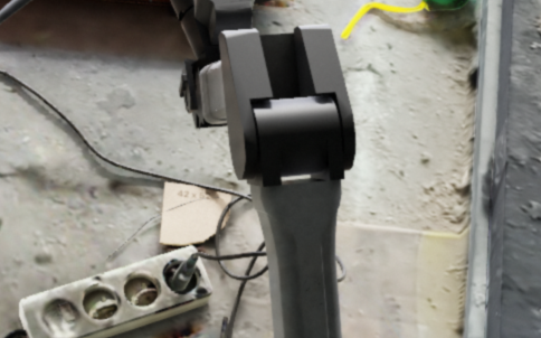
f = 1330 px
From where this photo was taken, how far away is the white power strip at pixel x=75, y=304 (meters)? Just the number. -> 1.39
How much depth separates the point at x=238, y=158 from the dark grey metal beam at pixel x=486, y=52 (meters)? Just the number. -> 0.56
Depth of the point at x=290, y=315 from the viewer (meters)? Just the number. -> 1.04
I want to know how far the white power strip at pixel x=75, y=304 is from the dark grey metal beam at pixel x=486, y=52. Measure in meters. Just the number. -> 0.59
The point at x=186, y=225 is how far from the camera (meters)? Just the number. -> 1.49
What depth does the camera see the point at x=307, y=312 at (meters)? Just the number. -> 1.04
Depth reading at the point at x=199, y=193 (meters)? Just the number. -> 1.51
